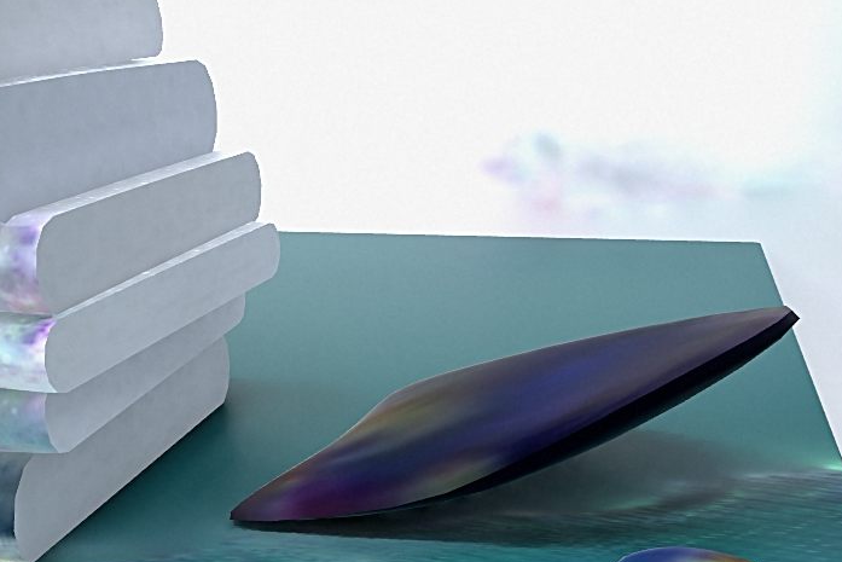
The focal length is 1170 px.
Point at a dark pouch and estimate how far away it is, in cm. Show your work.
Position in the image: (515, 407)
Opposite edges: (261, 487), (766, 349)
Size in pixels = sqrt((766 - 261)^2 + (487 - 349)^2) = 524 px
Real size: about 28.4 cm
Distance from the camera = focal length * real size / size in pixels = 1170 * 28.4 / 524 = 63.4 cm
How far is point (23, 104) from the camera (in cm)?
55.0
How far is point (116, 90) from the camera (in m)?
0.637
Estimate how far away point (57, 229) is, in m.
0.548
